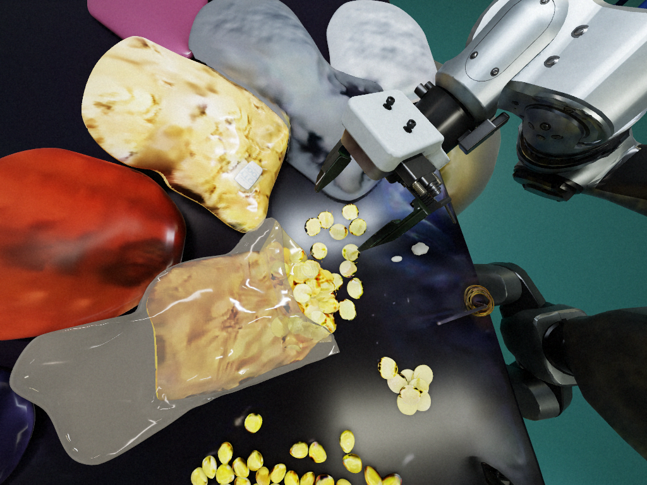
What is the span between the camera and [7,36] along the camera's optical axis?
1.661 feet

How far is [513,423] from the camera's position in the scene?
339 mm

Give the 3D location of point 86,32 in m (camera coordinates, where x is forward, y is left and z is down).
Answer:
(0.502, 0.579, -0.514)

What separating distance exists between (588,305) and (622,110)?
1.60 meters

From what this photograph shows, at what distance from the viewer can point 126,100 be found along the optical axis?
34.4 centimetres

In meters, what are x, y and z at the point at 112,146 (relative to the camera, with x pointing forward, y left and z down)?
(0.358, 0.368, -0.168)

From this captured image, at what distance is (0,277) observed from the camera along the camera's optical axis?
33.2 cm

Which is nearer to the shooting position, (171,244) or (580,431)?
(171,244)

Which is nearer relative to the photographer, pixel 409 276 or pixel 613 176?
pixel 613 176

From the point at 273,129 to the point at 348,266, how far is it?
0.28 meters

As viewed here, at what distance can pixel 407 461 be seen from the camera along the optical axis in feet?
1.09

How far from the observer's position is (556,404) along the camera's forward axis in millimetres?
400

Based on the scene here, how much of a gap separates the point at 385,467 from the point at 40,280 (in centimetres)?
63.2

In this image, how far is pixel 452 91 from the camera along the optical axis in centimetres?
14.3

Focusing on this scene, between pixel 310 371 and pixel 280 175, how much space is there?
0.38 metres

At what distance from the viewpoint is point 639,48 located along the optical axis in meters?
0.10

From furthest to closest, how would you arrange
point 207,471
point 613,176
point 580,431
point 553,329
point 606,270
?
point 606,270 > point 580,431 > point 553,329 > point 207,471 > point 613,176

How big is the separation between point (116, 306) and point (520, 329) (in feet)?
2.40

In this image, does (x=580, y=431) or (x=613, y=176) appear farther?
(x=580, y=431)

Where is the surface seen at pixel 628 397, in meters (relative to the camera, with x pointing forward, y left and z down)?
(0.231, -0.343, 0.175)

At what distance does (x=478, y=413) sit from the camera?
1.125 feet

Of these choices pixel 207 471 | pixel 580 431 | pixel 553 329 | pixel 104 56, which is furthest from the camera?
pixel 580 431

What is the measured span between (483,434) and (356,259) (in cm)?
35.2
